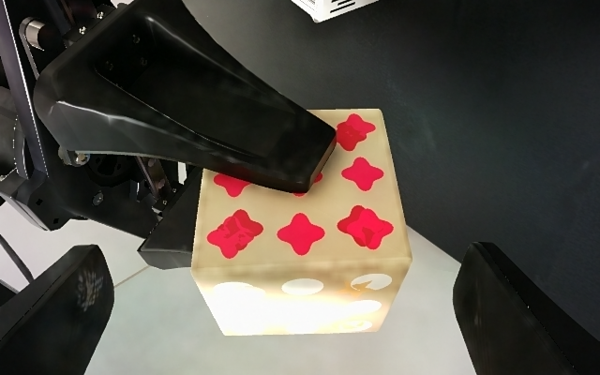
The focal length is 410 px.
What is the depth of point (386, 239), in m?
0.105
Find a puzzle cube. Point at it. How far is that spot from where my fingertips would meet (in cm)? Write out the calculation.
Where the fingertips would meet: pixel (282, 269), depth: about 11.7 cm
Puzzle cube: pixel (290, 262), depth: about 10.2 cm
Ahead = object depth - fingertip depth = 10.2 - 11.7 = -1.5 cm
Right of the fingertips: about 0.3 cm
Down from the fingertips: about -0.5 cm
Straight-line distance = sqrt(ahead^2 + right^2 + down^2) = sqrt((-1.5)^2 + 0.3^2 + (-0.5)^2) = 1.6 cm
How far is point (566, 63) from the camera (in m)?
0.220
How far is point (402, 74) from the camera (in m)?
0.317
